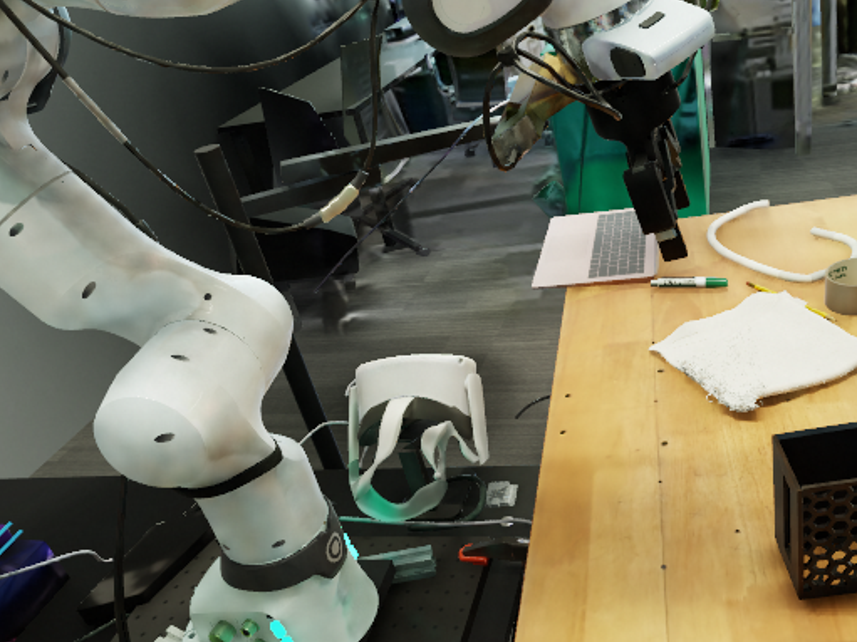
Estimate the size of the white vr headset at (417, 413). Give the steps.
Physical size ≈ 20.8 cm
Edges: (417, 355), (417, 515)
Size in pixels = 515 - 355 = 160 px
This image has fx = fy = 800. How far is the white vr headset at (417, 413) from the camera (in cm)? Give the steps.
Depth = focal length * physical size / size in pixels = 800 * 20.8 / 160 = 104.0 cm
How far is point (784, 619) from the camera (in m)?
0.724
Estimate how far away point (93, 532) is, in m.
1.214
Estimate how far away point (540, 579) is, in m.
0.821
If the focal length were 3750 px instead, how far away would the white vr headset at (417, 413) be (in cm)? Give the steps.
Depth = focal length * physical size / size in pixels = 3750 * 20.8 / 160 = 487.5 cm
